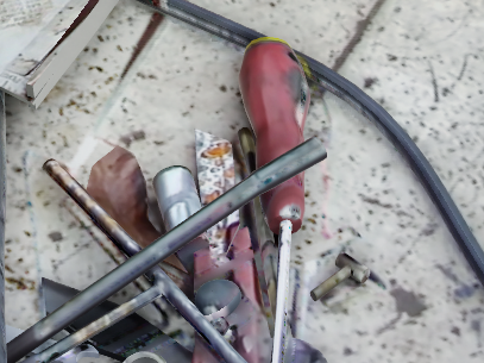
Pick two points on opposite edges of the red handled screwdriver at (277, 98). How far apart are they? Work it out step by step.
Real span ≈ 3.2 cm
Edges: (243, 106), (309, 92)
Span in pixels = √((309 - 243)² + (106 - 92)²) = 67 px
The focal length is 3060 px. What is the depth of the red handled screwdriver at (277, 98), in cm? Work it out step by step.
Distance from the camera = focal length · real span / span in pixels = 3060 · 3.2 / 67 = 146.1 cm
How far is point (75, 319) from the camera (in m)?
1.358
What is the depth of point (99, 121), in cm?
146.4
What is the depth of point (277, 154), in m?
1.415
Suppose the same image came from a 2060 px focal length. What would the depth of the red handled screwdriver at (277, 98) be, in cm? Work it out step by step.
Distance from the camera = focal length · real span / span in pixels = 2060 · 3.2 / 67 = 98.4 cm
